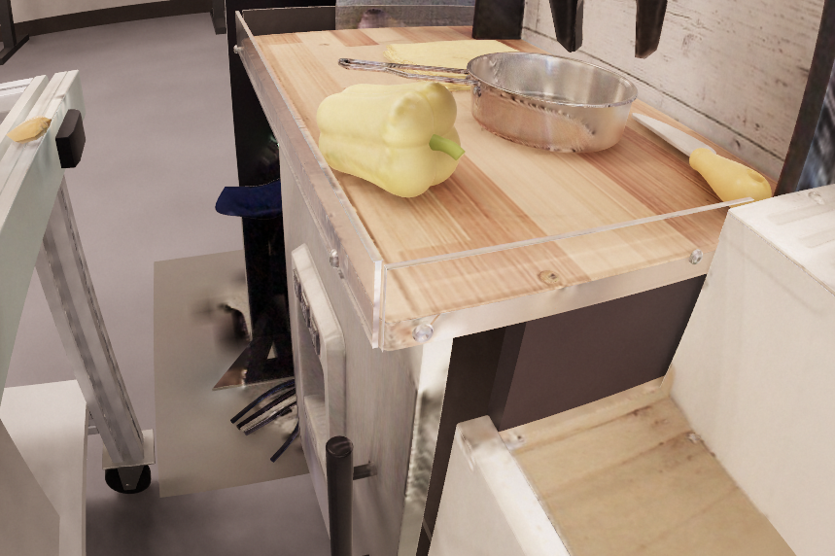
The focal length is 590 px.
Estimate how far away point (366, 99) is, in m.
0.24
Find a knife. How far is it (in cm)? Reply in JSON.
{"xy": [745, 184], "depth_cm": 23.2}
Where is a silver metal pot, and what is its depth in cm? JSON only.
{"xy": [528, 112], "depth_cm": 28.7}
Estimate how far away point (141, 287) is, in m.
1.05
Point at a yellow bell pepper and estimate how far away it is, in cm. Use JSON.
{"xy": [402, 139], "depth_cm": 22.7}
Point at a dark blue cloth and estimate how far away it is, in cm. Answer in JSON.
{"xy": [260, 196], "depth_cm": 78.4}
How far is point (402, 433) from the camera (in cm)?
25.0
